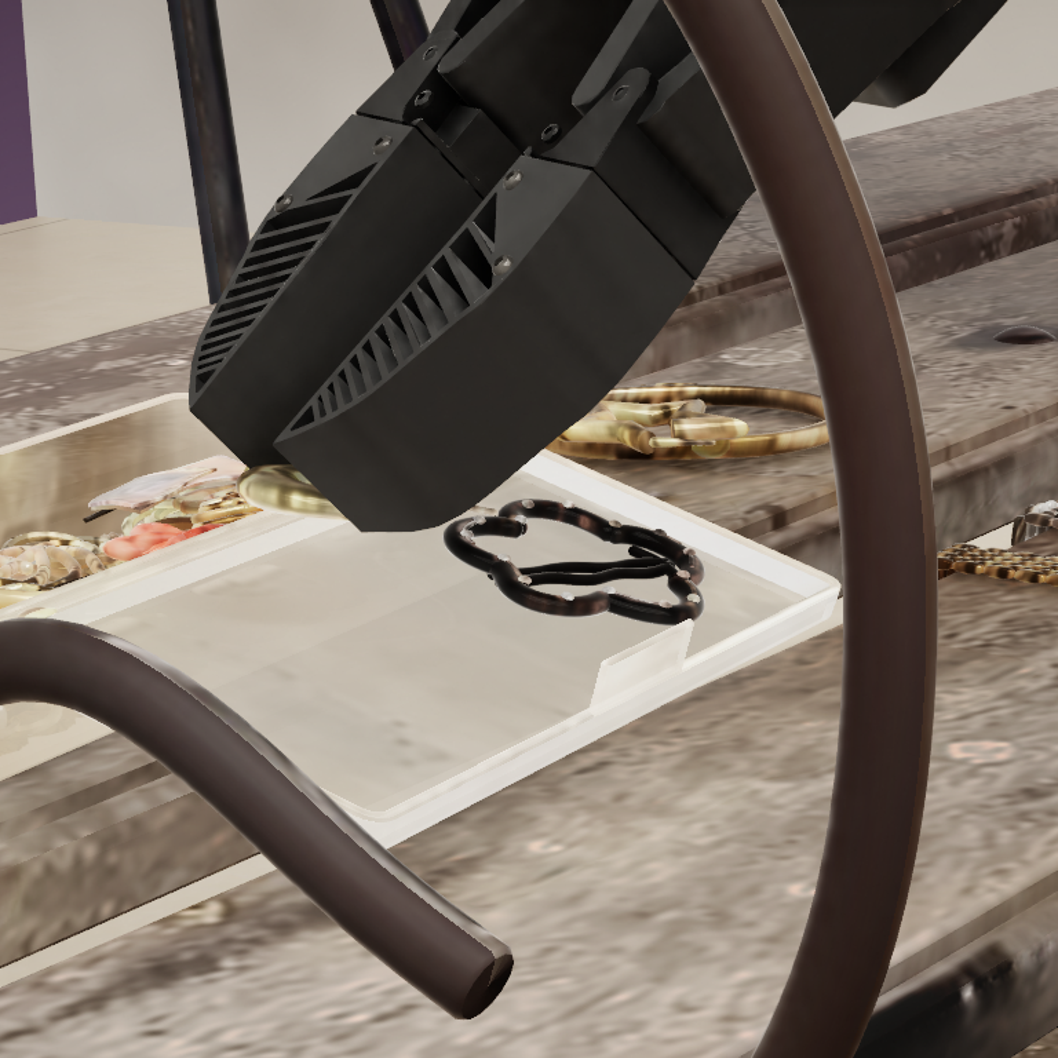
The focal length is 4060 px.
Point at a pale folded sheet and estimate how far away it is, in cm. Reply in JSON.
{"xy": [177, 482], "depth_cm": 72.5}
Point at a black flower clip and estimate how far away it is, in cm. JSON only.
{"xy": [690, 601], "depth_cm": 68.8}
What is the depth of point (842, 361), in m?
0.383
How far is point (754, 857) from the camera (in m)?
0.590
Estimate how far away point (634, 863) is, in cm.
58.8
